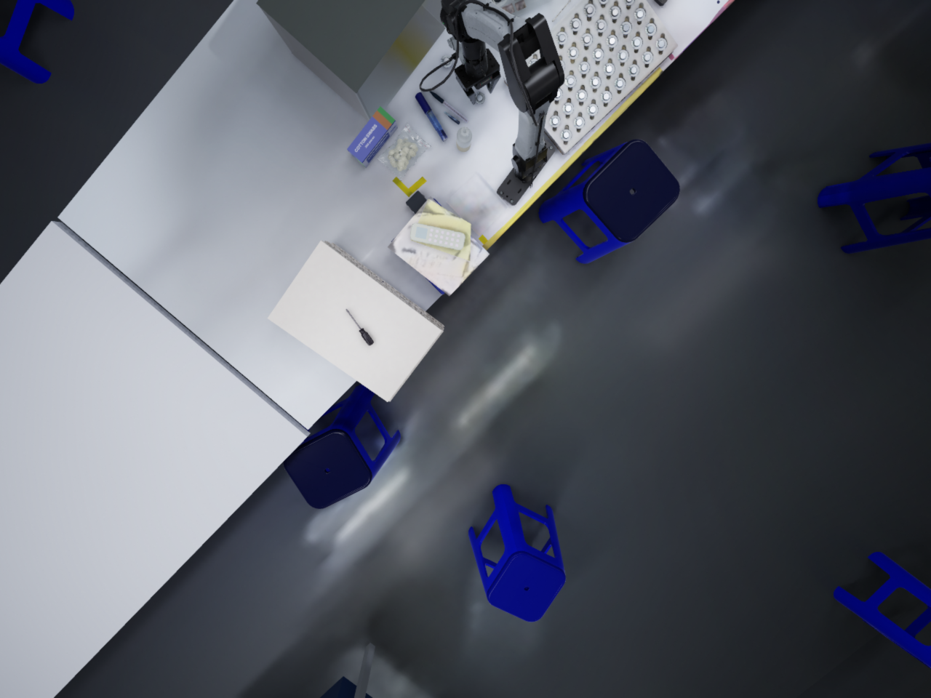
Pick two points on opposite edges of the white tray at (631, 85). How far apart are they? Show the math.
Real size ≈ 26.9 cm
Edges: (555, 25), (624, 98)
Apparent size = √((624 - 555)² + (98 - 25)²) = 100 px
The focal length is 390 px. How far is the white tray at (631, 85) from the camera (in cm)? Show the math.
Distance from the camera = focal length × real size / apparent size = 390 × 26.9 / 100 = 104.9 cm
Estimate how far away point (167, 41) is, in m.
1.705
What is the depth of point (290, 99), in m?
1.101
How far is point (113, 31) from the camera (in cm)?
169.0
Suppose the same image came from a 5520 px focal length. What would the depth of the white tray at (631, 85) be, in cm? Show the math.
Distance from the camera = focal length × real size / apparent size = 5520 × 26.9 / 100 = 1484.9 cm
